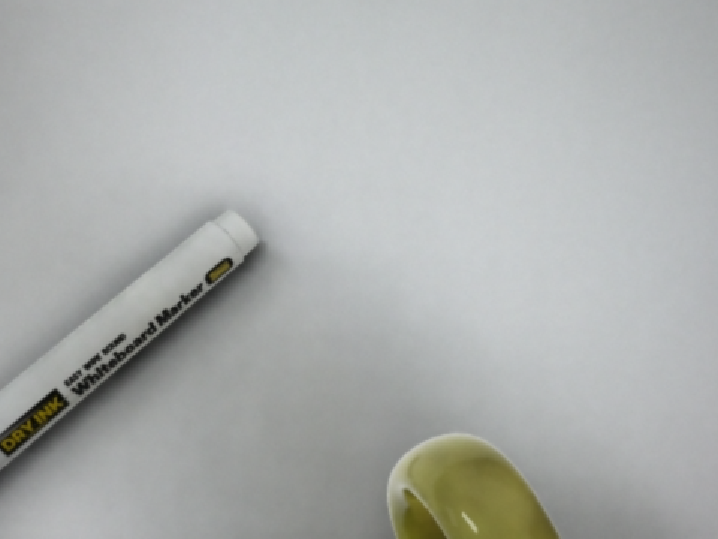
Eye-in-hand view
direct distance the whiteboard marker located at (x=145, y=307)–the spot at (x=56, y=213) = 2 inches
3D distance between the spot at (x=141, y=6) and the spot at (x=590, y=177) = 6 inches
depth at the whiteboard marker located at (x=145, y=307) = 10 inches
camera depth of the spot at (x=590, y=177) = 11 inches
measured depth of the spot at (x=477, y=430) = 10 inches
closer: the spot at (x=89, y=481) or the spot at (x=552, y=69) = The spot at (x=89, y=481)
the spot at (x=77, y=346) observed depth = 9 inches
